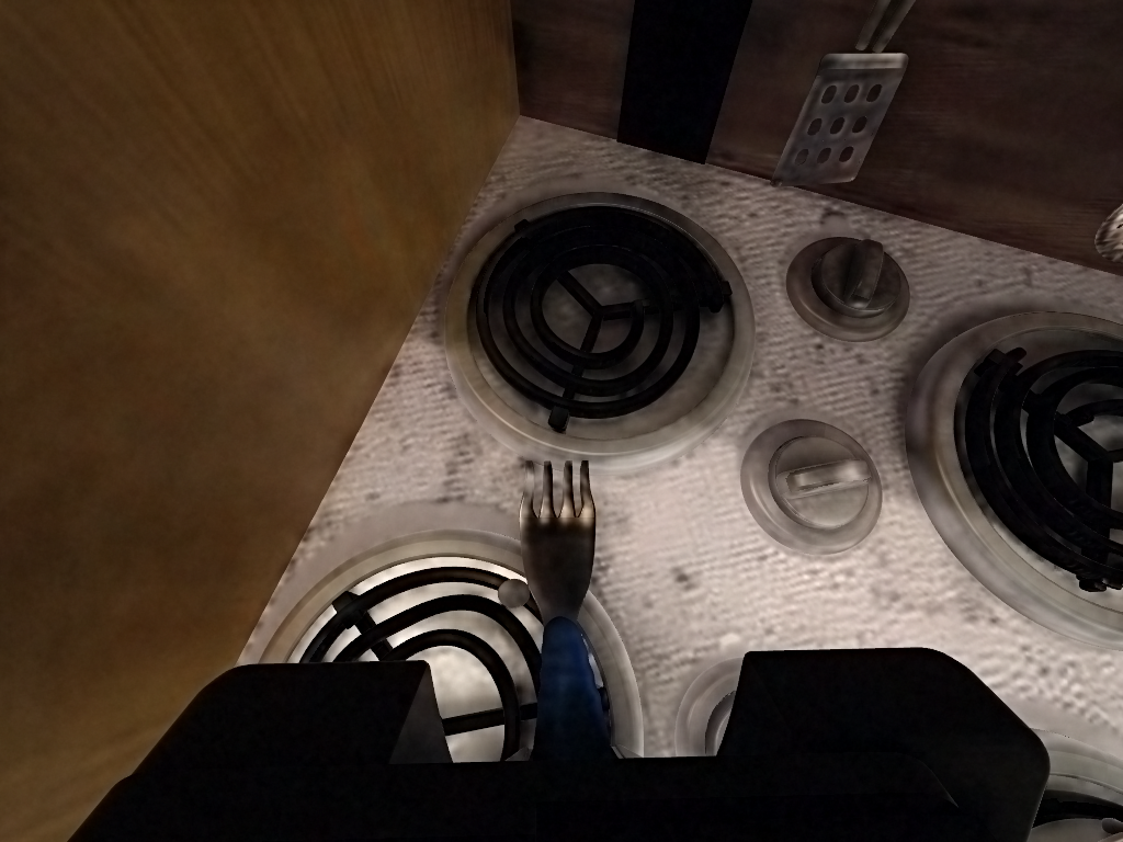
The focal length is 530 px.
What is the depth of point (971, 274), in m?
0.24
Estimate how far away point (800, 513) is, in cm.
19.4
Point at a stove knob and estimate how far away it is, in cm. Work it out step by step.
Position in the image: (827, 496)
Opposite edges: (807, 527), (829, 438)
Apparent size = sqrt((829 - 807)**2 + (527 - 438)**2) = 92 px
Physical size ~ 3.6 cm
Depth = focal length * physical size / apparent size = 530 * 3.6 / 92 = 20.7 cm
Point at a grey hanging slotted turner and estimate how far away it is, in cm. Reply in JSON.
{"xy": [793, 174], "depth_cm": 19.0}
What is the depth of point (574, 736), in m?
0.14
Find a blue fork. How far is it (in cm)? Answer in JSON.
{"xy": [543, 545], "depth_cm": 17.2}
